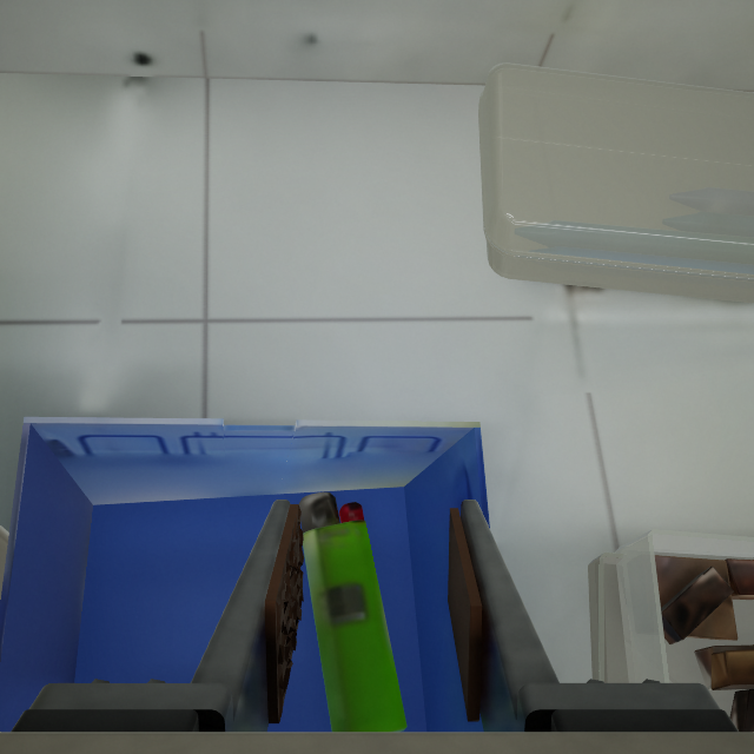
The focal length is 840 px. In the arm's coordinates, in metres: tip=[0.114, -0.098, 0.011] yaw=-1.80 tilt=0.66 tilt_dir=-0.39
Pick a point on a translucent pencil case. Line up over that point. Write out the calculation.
Translucent pencil case: at (685, 216)
Spot straight below the gripper: (342, 608)
Error right in the picture ≈ 0.134 m
Error up in the picture ≈ 0.156 m
Picture right, in the arm's axes = (cos(yaw), sin(yaw)) = (cos(-1.80), sin(-1.80)) = (-0.227, -0.974)
Picture up, in the arm's axes = (-sin(yaw), cos(yaw)) = (0.974, -0.227)
Move = error right · picture right + error up · picture up = 0.134 · (-0.227, -0.974) + 0.156 · (0.974, -0.227) = (0.122, -0.166) m
Goal = tip + move = (0.114, -0.098) + (0.122, -0.166) = (0.236, -0.264) m
Length of the move = √(0.122² + (-0.166)²) = 0.206 m
Lined up before the move (within 0.02 m)? 0.206 ≥ 0.02, so no
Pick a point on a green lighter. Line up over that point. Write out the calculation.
Green lighter: at (348, 668)
Spot straight below the gripper: (342, 608)
Error right in the picture ≈ 0.002 m
Error up in the picture ≈ -0.019 m
Picture right, in the arm's axes = (cos(yaw), sin(yaw)) = (cos(-1.80), sin(-1.80)) = (-0.227, -0.974)
Picture up, in the arm's axes = (-sin(yaw), cos(yaw)) = (0.974, -0.227)
Move = error right · picture right + error up · picture up = 0.002 · (-0.227, -0.974) + (-0.019) · (0.974, -0.227) = (-0.019, 0.002) m
Goal = tip + move = (0.114, -0.098) + (-0.019, 0.002) = (0.095, -0.096) m
Length of the move = √((-0.019)² + 0.002²) = 0.019 m
Lined up before the move (within 0.02 m)? 0.019 < 0.02, so yes
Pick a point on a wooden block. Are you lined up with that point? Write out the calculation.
Wooden block: at (687, 612)
Spot straight below the gripper: (342, 608)
Error right in the picture ≈ 0.116 m
Error up in the picture ≈ -0.001 m
Picture right, in the arm's axes = (cos(yaw), sin(yaw)) = (cos(-1.80), sin(-1.80)) = (-0.227, -0.974)
Picture up, in the arm's axes = (-sin(yaw), cos(yaw)) = (0.974, -0.227)
Move = error right · picture right + error up · picture up = 0.116 · (-0.227, -0.974) + (-0.001) · (0.974, -0.227) = (-0.027, -0.113) m
Goal = tip + move = (0.114, -0.098) + (-0.027, -0.113) = (0.087, -0.211) m
Length of the move = √((-0.027)² + (-0.113)²) = 0.116 m
Lined up (within 0.02 m)? 0.116 ≥ 0.02, so no
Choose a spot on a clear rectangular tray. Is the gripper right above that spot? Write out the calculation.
Clear rectangular tray: at (610, 666)
Spot straight below the gripper: (342, 608)
Error right in the picture ≈ 0.099 m
Error up in the picture ≈ -0.016 m
Picture right, in the arm's axes = (cos(yaw), sin(yaw)) = (cos(-1.80), sin(-1.80)) = (-0.227, -0.974)
Picture up, in the arm's axes = (-sin(yaw), cos(yaw)) = (0.974, -0.227)
Move = error right · picture right + error up · picture up = 0.099 · (-0.227, -0.974) + (-0.016) · (0.974, -0.227) = (-0.038, -0.093) m
Goal = tip + move = (0.114, -0.098) + (-0.038, -0.093) = (0.076, -0.191) m
Length of the move = √((-0.038)² + (-0.093)²) = 0.100 m
Lined up (within 0.02 m)? 0.100 ≥ 0.02, so no
